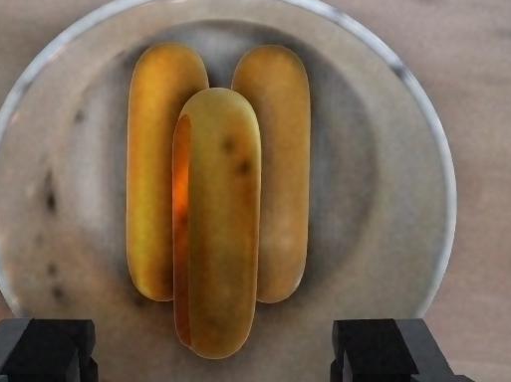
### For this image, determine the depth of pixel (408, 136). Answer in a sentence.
Pixel (408, 136) is at a depth of 0.150 metres.

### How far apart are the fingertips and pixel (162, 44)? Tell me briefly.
Distance from the fingertips to pixel (162, 44): 0.084 metres.

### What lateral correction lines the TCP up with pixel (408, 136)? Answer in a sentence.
Lining my fingers up with pixel (408, 136) takes a sideways move of 0.047 metres to the right.

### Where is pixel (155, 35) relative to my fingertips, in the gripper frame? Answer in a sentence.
The fingertips will meet pixel (155, 35) after a gripper-frame move of 0.018 metres to the left, 0.047 metres up and 0.074 metres forward.

